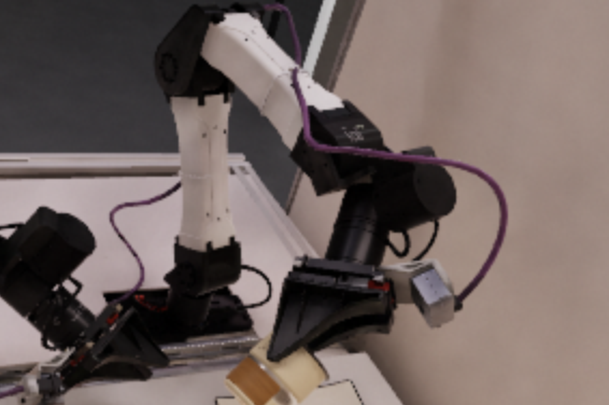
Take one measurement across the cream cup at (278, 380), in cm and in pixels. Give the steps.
Real size ~ 7.1 cm
Opposite edges: (249, 351), (300, 402)
Size in the image = sqrt((300 - 249)**2 + (402 - 351)**2) = 72 px
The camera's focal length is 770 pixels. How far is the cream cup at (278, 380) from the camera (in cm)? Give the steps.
Distance = focal length * real size / size in the image = 770 * 7.1 / 72 = 75.9 cm
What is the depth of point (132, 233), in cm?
126.8
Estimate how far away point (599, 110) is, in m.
0.818
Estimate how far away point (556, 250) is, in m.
0.881
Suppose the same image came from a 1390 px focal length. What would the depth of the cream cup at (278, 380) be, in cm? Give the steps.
Distance = focal length * real size / size in the image = 1390 * 7.1 / 72 = 137.1 cm
